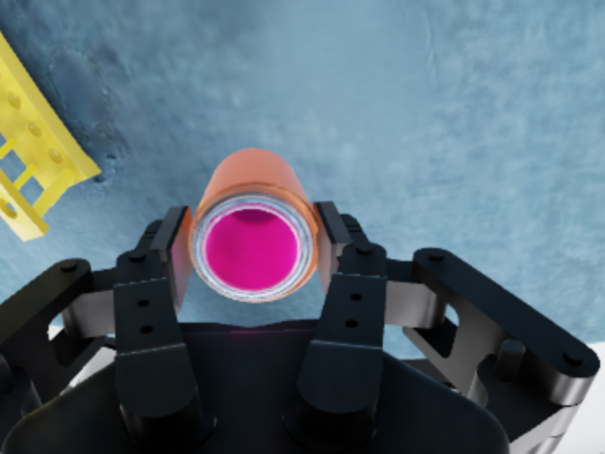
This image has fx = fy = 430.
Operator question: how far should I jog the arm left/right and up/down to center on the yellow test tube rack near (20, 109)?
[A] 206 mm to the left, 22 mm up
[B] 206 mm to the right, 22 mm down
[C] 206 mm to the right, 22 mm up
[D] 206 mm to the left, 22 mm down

[A] 206 mm to the left, 22 mm up

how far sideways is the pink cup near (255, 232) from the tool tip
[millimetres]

1 mm to the right

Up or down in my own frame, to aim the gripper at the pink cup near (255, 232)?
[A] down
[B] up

[A] down

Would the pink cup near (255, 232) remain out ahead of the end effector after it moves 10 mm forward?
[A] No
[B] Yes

[B] Yes

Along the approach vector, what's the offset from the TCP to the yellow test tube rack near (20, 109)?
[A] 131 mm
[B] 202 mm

[B] 202 mm

